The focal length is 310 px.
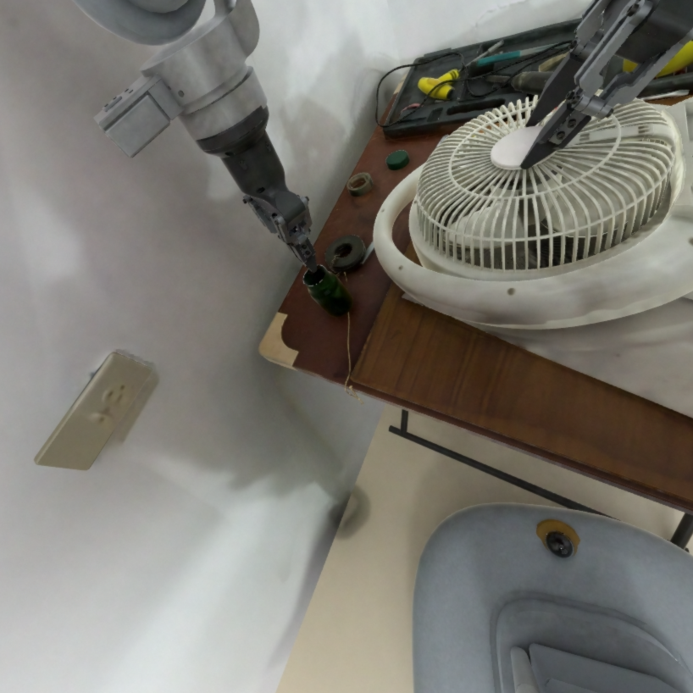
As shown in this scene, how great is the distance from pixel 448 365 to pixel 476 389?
0.126 ft

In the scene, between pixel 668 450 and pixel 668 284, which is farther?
pixel 668 450

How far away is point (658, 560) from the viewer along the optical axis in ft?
2.001

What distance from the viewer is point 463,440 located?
1.031 meters

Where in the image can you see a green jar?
(338, 304)

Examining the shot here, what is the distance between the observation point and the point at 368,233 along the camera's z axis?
527 mm

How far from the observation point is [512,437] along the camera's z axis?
32.9 centimetres

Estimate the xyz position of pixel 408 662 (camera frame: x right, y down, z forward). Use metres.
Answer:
(0.145, 0.771, 0.876)

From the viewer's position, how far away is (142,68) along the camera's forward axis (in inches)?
7.68

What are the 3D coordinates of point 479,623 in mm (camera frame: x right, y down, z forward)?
(235, 494, 645)

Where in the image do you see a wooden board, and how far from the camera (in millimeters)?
(418, 373), 384 millimeters

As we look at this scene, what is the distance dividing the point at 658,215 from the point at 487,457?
2.765 feet

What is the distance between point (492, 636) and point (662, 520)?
518mm

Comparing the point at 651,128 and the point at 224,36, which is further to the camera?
the point at 651,128

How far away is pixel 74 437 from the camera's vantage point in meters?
0.327

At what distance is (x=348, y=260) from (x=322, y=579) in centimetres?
98.1

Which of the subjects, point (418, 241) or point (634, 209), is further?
point (418, 241)

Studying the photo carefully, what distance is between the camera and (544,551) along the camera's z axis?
0.656 metres

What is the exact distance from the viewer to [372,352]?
41.7cm
